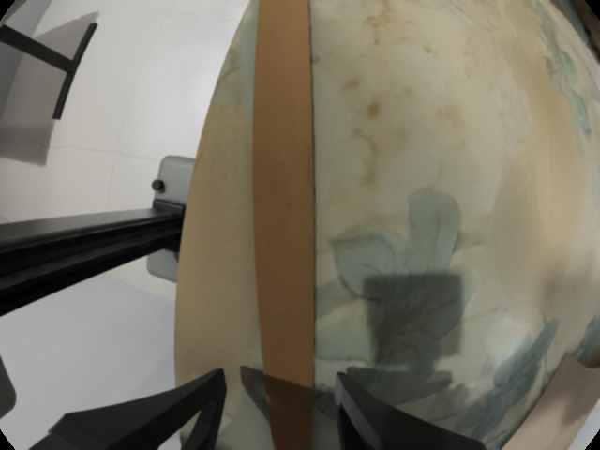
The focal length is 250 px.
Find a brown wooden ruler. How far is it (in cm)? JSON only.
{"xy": [277, 37], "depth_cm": 9.1}
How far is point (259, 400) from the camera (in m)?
0.112
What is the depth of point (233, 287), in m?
0.105
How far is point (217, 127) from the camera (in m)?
0.098
